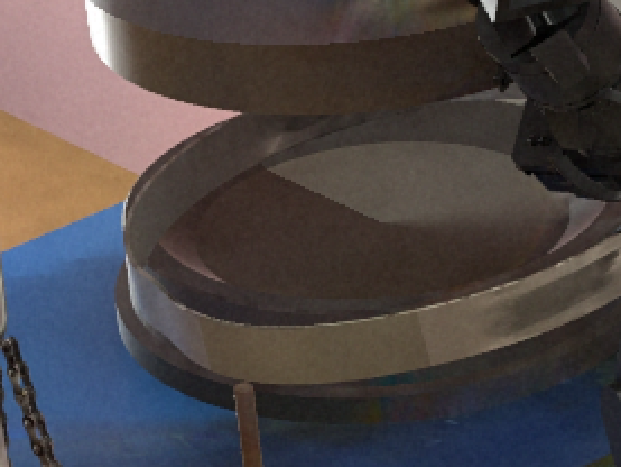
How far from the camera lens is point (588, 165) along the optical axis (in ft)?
7.420

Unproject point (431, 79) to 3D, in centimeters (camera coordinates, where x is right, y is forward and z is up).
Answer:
(5.9, 233.8, 7.5)

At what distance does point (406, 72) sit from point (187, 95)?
0.116 m

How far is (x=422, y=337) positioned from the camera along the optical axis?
89.63 inches

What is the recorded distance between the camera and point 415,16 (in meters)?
2.315

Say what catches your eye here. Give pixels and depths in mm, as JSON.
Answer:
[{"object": "metal band", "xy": [211, 158], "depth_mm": 2511}, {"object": "dark chain", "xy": [45, 445], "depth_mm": 2309}]

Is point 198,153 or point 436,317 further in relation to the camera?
point 198,153

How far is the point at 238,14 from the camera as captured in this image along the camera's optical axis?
2.326 metres

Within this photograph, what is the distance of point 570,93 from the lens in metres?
2.197

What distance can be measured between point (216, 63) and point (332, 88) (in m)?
0.061

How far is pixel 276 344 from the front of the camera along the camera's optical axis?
2.294 metres

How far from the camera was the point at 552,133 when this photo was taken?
87.55 inches

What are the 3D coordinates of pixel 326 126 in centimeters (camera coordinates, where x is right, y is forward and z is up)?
(0.8, 254.8, 5.7)

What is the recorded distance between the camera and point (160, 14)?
2.353 m

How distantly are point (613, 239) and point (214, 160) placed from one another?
29.9 centimetres

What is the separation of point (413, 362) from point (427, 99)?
0.459 feet
